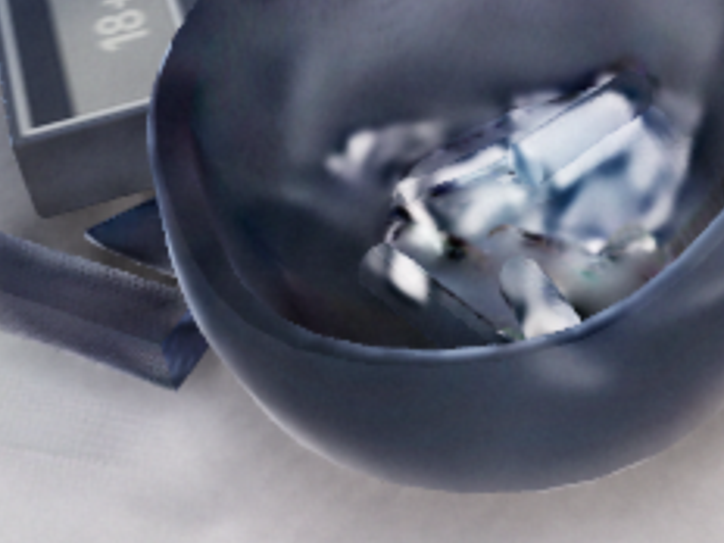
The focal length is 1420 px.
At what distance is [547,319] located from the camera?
0.592ft

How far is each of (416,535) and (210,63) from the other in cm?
7.0

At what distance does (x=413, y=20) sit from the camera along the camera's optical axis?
220mm

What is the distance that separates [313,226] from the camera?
0.706 feet

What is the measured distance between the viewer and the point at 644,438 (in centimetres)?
17.8

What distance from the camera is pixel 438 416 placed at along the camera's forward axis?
0.562ft

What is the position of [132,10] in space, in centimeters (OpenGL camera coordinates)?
(-4.1, 4.6, -25.2)

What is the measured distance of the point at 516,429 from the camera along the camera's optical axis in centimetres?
17.2

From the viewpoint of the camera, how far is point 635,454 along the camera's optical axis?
180 mm

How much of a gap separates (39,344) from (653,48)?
0.345ft

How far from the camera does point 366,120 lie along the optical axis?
22.4cm

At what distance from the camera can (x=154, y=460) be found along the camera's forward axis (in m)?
0.206

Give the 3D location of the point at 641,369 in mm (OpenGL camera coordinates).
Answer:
(33, -12, -170)

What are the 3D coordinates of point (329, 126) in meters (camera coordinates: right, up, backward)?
(-0.005, 0.022, -0.219)

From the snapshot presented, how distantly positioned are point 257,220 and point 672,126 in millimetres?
65
